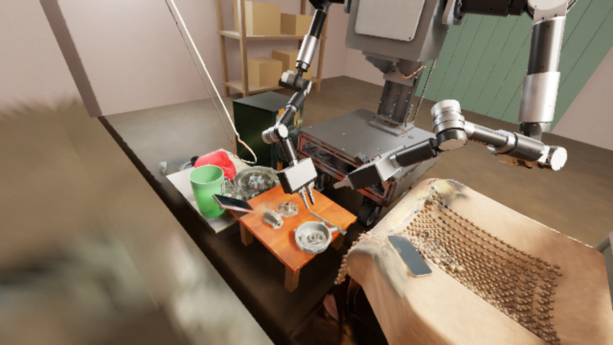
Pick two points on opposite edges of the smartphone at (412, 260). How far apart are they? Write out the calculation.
True size ≈ 12.0 cm
Edge pixels: (393, 235), (424, 276)
Size in the image = √((424 − 393)² + (276 − 235)²) = 51 px
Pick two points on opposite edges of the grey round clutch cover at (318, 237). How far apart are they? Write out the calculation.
True size ≈ 12.2 cm
Edge pixels: (295, 237), (331, 237)
Size in the image = 331 − 295 = 36 px
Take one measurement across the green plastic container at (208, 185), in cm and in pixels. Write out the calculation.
True size ≈ 21.5 cm
Edge pixels: (203, 165), (216, 217)
Size in the image = √((216 − 203)² + (217 − 165)²) = 54 px
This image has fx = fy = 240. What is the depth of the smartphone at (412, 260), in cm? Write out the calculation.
Depth = focal length × true size / size in the image = 240 × 12.0 / 51 = 56.5 cm
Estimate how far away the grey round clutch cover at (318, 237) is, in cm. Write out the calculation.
Depth = focal length × true size / size in the image = 240 × 12.2 / 36 = 81.3 cm
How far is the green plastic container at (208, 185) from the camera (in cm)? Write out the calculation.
Depth = focal length × true size / size in the image = 240 × 21.5 / 54 = 95.6 cm
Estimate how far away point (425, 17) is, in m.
0.720
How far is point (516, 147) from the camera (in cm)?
51.8
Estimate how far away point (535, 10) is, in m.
0.575
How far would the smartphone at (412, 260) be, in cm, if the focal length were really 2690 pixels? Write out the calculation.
Depth = focal length × true size / size in the image = 2690 × 12.0 / 51 = 632.9 cm
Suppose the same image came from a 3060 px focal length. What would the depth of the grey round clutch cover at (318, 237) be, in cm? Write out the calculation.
Depth = focal length × true size / size in the image = 3060 × 12.2 / 36 = 1037.0 cm
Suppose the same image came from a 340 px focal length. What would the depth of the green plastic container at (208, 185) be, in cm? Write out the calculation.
Depth = focal length × true size / size in the image = 340 × 21.5 / 54 = 135.4 cm
